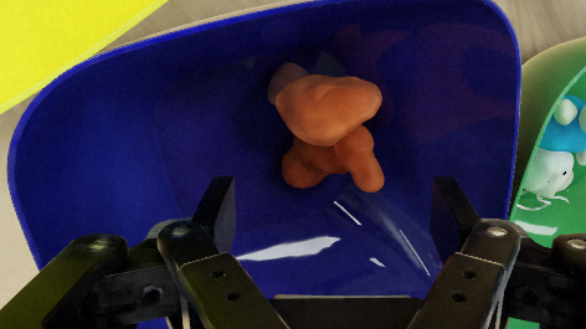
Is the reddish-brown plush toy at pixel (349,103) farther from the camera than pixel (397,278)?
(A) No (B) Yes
(A) No
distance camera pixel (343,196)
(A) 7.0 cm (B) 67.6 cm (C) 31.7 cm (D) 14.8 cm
(C) 31.7 cm
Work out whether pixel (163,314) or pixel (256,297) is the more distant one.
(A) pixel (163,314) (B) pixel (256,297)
(A) pixel (163,314)
